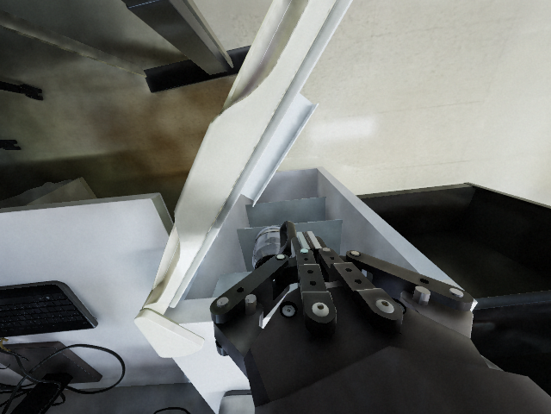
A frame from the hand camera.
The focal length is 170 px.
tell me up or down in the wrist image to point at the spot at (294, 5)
up
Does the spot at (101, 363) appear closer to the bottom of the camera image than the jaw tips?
yes
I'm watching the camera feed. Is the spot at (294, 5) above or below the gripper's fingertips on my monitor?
above
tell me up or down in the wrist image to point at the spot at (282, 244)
down
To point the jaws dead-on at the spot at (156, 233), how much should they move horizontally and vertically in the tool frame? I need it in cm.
26.5 to the left / 5.9 down
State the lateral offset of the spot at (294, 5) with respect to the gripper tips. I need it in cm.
1.4 to the left
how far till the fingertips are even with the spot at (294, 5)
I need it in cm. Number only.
0.6
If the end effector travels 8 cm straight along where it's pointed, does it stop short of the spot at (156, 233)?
yes
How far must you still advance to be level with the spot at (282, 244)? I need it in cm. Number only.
33.2
